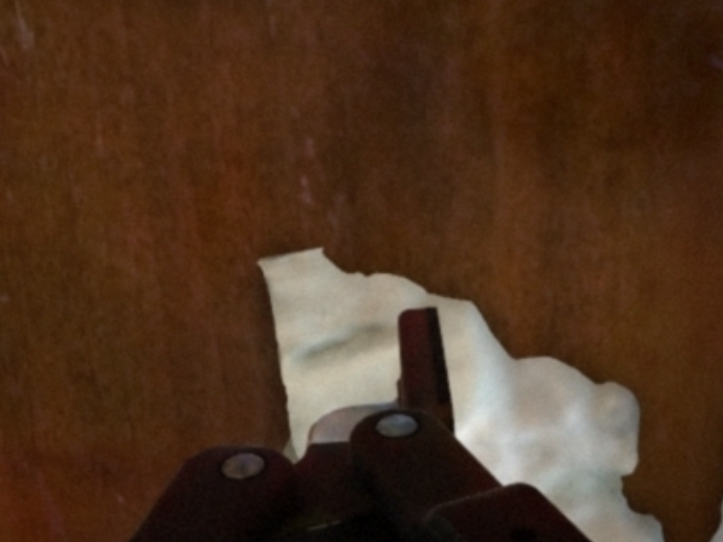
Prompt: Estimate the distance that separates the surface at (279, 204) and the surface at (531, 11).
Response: roughly 3.2 inches

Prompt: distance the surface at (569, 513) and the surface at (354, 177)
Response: Roughly 4.2 inches.

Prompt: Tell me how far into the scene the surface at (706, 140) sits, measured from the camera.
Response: I'd estimate 9.4 inches.

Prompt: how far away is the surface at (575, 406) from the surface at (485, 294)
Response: 1.5 inches

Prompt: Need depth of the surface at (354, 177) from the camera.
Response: That's 10.2 inches.

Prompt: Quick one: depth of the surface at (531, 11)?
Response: About 9.3 inches.

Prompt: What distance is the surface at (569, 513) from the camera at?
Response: I'd estimate 10.7 inches.

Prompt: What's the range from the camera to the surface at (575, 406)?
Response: It's roughly 10.3 inches from the lens.

